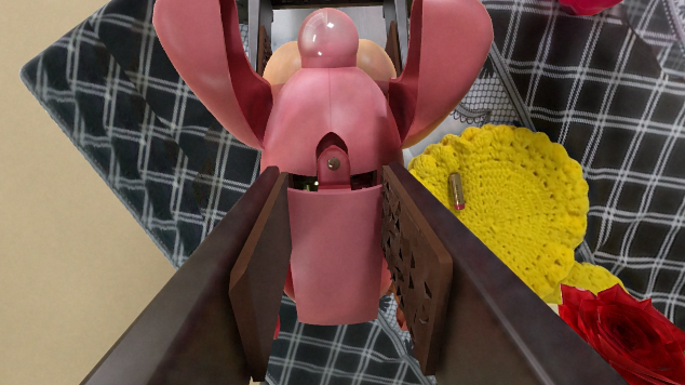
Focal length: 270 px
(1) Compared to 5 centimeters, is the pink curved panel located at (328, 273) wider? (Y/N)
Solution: N.
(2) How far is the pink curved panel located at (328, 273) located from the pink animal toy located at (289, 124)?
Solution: 5.0 centimeters.
